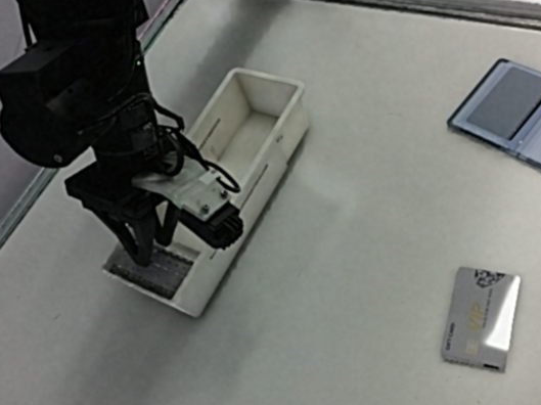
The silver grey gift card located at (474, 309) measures 5.4 cm across.
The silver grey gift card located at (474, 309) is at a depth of 54.1 cm.
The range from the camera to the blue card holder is 63.3 cm.
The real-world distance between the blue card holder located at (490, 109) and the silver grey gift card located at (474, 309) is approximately 21.8 cm.
